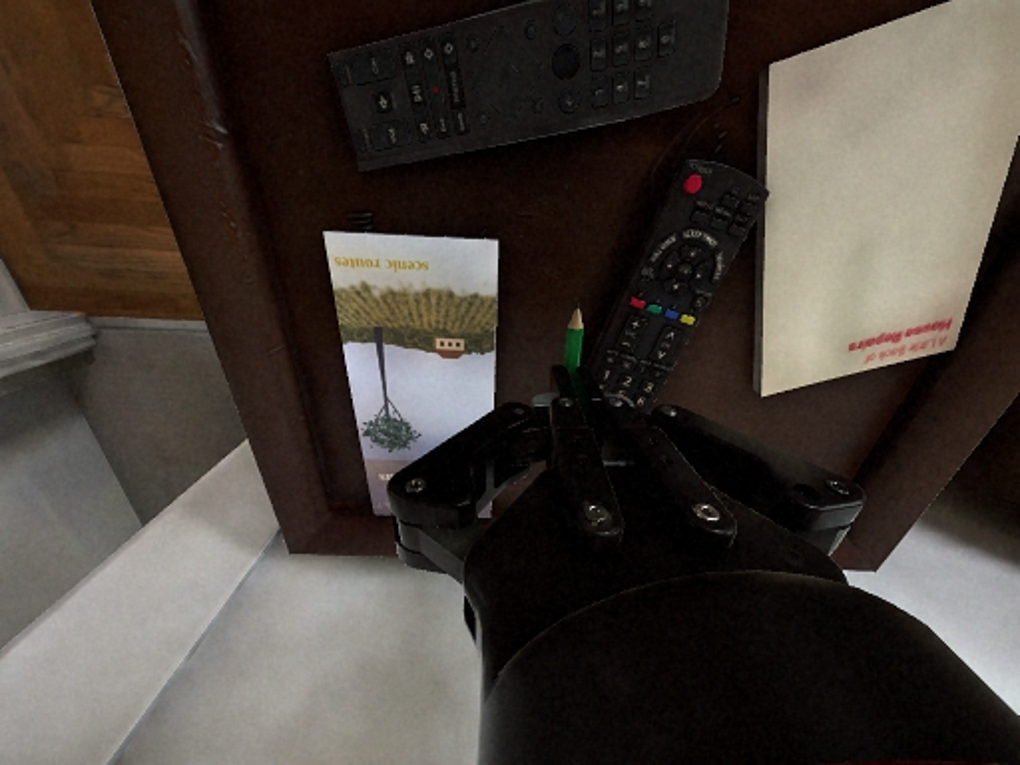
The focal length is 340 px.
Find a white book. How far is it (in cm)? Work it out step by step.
Position in the image: (925, 116)
Edges: (884, 366), (890, 22)
Apparent span = sqrt((890 - 884)**2 + (366 - 22)**2) = 344 px
Physical span ~ 18.6 cm
Distance from the camera = focal length * physical span / apparent span = 340 * 18.6 / 344 = 18.4 cm
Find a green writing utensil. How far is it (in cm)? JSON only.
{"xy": [578, 333], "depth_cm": 15.7}
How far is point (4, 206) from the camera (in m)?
0.773
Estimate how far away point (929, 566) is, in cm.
35.0
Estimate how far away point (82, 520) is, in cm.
103.5
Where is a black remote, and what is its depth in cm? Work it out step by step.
Position in the image: (674, 301)
Edges: (635, 261), (708, 301)
Apparent span = sqrt((708 - 635)**2 + (301 - 261)**2) = 83 px
Physical span ~ 5.0 cm
Distance from the camera = focal length * physical span / apparent span = 340 * 5.0 / 83 = 20.5 cm
